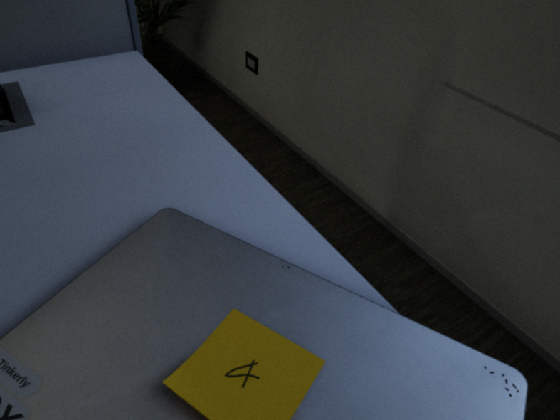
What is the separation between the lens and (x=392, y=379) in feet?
0.881

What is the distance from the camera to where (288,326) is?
294mm

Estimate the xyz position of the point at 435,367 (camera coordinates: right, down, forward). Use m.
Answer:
(0.106, 0.108, 0.276)

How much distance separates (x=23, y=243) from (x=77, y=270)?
65 mm

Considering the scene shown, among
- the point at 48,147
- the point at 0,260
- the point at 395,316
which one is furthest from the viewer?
the point at 48,147

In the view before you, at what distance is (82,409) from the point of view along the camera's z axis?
0.799ft

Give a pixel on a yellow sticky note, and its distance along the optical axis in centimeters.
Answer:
[241,386], 25.7 centimeters

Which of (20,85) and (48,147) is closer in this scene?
(48,147)

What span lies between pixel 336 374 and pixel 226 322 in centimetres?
8.5

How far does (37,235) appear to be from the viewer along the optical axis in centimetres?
37.0

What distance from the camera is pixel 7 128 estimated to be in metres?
0.499

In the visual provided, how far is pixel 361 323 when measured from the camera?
30.0cm

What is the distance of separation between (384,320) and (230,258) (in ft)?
0.437

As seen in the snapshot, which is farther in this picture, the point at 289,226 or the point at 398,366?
the point at 289,226

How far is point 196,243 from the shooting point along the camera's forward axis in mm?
351

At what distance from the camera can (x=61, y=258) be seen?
351 millimetres

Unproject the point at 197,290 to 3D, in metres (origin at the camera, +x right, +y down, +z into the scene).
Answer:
(-0.064, 0.063, 0.314)

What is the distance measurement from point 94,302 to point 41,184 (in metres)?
0.192
